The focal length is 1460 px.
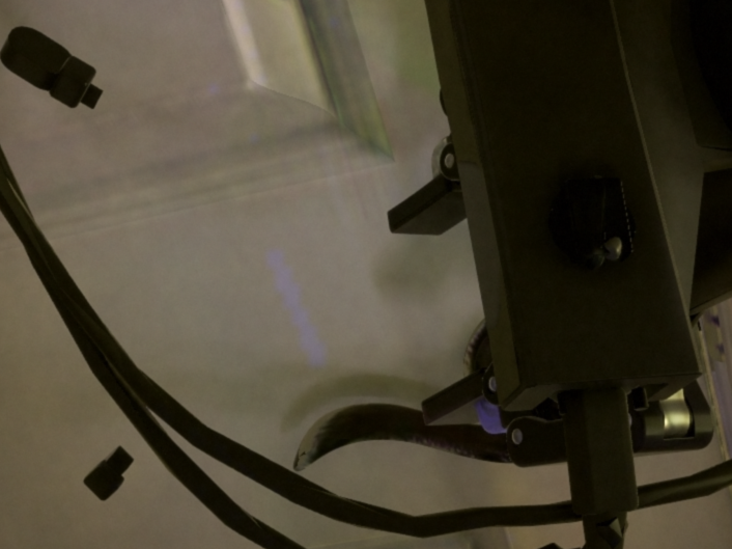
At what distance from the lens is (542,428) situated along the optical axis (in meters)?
0.415

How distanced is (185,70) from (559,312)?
0.328m

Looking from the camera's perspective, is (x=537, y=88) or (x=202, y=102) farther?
(x=202, y=102)

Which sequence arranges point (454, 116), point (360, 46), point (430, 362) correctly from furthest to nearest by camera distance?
1. point (430, 362)
2. point (360, 46)
3. point (454, 116)

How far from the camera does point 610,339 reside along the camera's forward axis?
0.285 meters

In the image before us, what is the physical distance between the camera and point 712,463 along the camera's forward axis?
62.8 centimetres

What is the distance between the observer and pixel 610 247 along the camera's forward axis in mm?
284

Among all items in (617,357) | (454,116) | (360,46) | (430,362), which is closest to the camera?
(617,357)

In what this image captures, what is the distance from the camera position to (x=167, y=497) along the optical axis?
2.217ft

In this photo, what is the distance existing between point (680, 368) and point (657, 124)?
55 mm

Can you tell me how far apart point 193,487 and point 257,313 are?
0.312 meters

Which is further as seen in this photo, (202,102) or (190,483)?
(202,102)

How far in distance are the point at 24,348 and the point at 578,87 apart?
40.5 cm

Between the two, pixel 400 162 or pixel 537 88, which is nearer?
pixel 537 88

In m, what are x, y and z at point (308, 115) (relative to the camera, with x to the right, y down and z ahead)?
(-0.023, -0.064, 0.590)

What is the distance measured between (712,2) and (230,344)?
1.156ft

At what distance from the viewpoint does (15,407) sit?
66.5 cm

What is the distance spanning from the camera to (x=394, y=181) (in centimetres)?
58.9

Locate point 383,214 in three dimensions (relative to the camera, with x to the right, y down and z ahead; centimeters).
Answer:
(0.7, -2.5, 59.6)

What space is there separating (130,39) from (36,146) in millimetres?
66

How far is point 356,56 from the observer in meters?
0.570

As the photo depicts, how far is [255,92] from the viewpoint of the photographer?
0.586m

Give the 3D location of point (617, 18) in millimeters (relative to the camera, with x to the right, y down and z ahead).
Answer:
(54, -55, 312)
